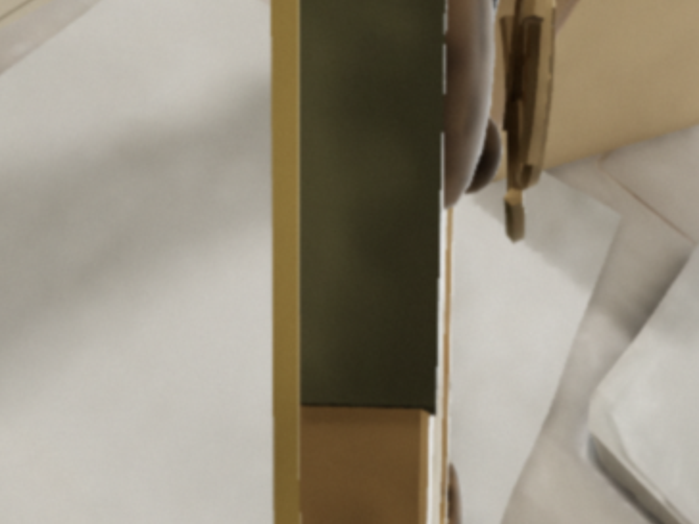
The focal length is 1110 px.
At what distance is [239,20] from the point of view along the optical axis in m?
0.76

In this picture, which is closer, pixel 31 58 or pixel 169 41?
pixel 31 58

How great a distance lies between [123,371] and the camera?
1.809 ft

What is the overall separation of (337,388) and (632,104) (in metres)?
0.72

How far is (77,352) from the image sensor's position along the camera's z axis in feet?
1.80

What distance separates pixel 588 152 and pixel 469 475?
0.32m

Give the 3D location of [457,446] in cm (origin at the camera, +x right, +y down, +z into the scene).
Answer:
(5.8, 9.9, 59.3)

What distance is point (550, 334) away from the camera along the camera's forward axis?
0.67m

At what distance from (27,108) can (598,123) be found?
380 mm

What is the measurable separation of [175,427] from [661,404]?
0.28 meters

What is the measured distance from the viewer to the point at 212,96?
2.301ft

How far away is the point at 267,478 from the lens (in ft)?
1.77

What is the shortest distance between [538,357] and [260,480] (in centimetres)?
20.1

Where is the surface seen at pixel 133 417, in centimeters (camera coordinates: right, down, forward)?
(-10.1, 7.3, 53.7)

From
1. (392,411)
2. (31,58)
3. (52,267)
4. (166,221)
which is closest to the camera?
(392,411)

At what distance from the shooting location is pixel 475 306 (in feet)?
2.19

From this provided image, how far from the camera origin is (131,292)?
0.58 meters

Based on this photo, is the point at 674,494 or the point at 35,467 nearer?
the point at 35,467

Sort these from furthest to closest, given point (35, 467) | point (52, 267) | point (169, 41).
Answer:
1. point (169, 41)
2. point (52, 267)
3. point (35, 467)

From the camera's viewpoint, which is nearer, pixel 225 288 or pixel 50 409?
pixel 50 409

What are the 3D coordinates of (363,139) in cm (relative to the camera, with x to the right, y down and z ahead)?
(0.1, -1.1, 10.1)

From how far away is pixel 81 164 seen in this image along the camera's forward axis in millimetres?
627
